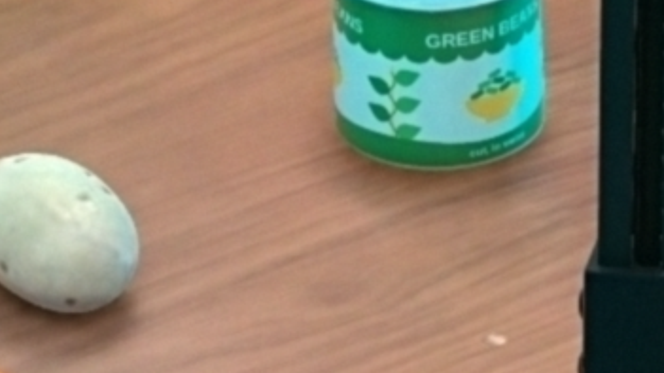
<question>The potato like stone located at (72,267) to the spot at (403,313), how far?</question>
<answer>9.3 centimeters</answer>
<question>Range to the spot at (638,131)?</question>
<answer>80.1 centimeters</answer>
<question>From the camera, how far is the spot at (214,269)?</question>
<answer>114.3 centimeters</answer>
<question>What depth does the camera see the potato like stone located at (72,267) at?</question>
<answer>110.2 centimeters</answer>
